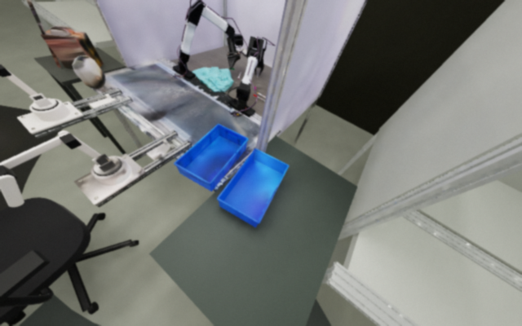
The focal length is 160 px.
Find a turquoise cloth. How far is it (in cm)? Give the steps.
Pixel: (212, 75)
Endpoints: (199, 79), (232, 79)
Apparent size = 232 - 199 = 33 px
True size ≈ 25.8 cm
Distance from the camera = focal length × true size / apparent size = 160 × 25.8 / 33 = 125.1 cm
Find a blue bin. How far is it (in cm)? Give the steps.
Pixel: (216, 160)
Endpoints: (191, 180), (231, 130)
Apparent size = √((231 - 191)² + (180 - 130)²) = 64 px
True size ≈ 33.9 cm
Distance from the camera = focal length × true size / apparent size = 160 × 33.9 / 64 = 84.8 cm
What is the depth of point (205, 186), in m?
0.742
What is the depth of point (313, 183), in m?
0.875
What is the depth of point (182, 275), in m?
0.560
